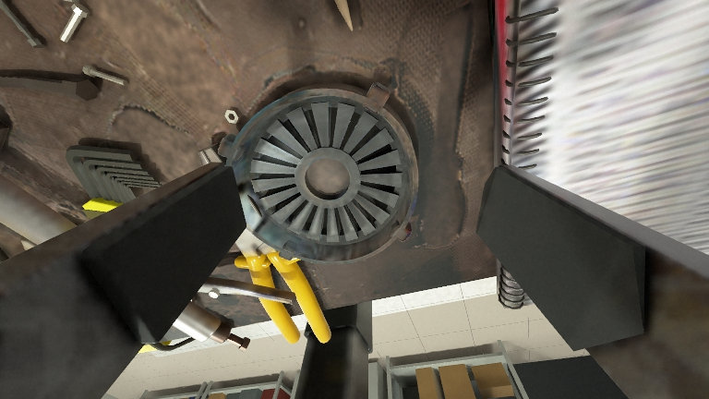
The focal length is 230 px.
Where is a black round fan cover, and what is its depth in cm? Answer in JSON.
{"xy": [389, 184], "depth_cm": 13.9}
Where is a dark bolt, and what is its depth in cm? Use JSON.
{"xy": [69, 85], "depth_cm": 11.7}
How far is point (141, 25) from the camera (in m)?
0.111
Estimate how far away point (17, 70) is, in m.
0.125
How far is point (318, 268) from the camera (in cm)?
19.3
